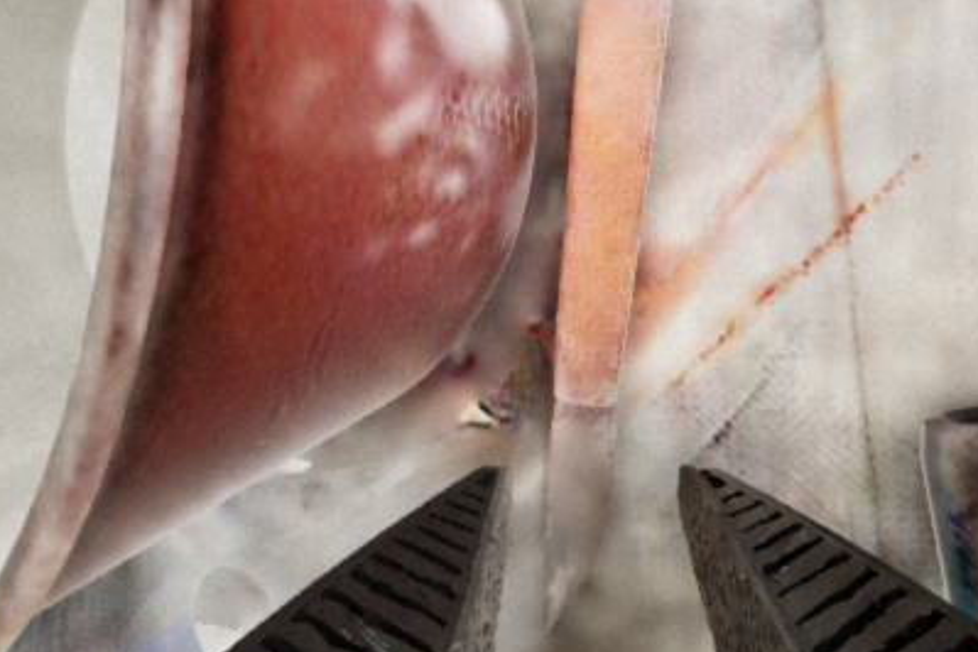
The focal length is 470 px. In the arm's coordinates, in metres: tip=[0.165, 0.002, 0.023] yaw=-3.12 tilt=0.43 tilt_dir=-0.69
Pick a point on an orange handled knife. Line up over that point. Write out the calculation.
Orange handled knife: pixel (591, 238)
Going straight down, the gripper lands at: (632, 406)
Error right in the image: about -0.007 m
Error up in the image: about 0.043 m
Image right, in the arm's axes = (cos(yaw), sin(yaw)) = (cos(-3.12), sin(-3.12)) = (-1.000, -0.022)
Image up, in the arm's axes = (-sin(yaw), cos(yaw)) = (0.022, -1.000)
Move = error right * image right + error up * image up = -0.007 * (-1.000, -0.022) + 0.043 * (0.022, -1.000) = (0.008, -0.043) m
Goal = tip + move = (0.165, 0.002) + (0.008, -0.043) = (0.173, -0.041) m
Length of the move = sqrt(0.008^2 + (-0.043)^2) = 0.044 m
Lined up already (within 0.02 m)? 0.044 >= 0.02, so no
